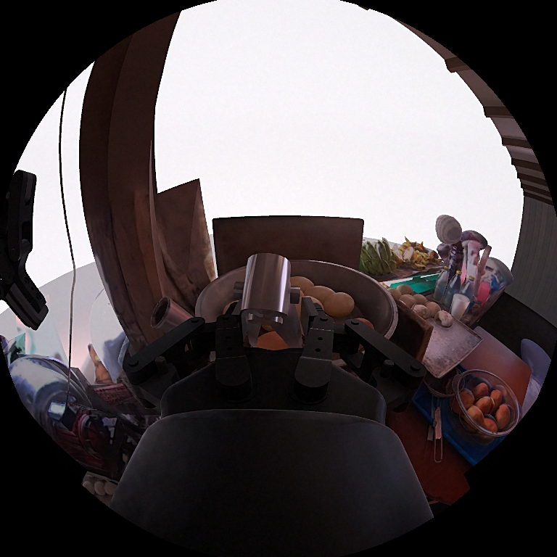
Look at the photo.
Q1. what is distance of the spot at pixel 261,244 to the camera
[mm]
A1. ~565 millimetres

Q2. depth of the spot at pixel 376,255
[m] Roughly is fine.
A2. ~0.66 metres

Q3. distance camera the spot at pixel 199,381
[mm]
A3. ~63 millimetres

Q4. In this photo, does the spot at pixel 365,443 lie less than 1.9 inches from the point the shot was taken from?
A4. Yes

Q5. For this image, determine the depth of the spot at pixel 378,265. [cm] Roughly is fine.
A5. ~65 centimetres

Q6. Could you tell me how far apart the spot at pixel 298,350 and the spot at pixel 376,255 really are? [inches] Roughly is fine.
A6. ~27 inches

